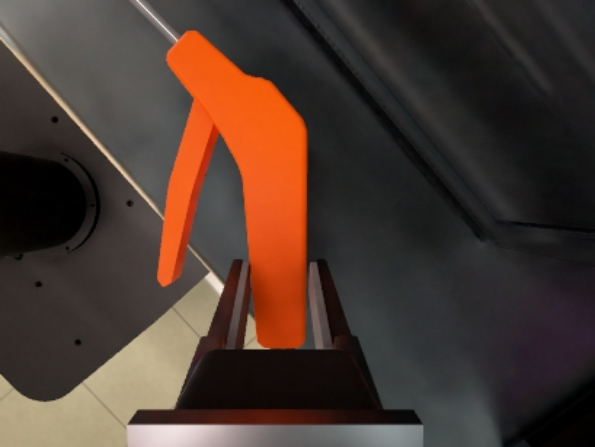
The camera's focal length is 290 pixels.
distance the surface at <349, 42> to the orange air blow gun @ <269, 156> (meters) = 0.093
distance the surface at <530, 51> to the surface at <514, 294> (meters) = 0.171
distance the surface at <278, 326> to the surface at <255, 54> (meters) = 0.169
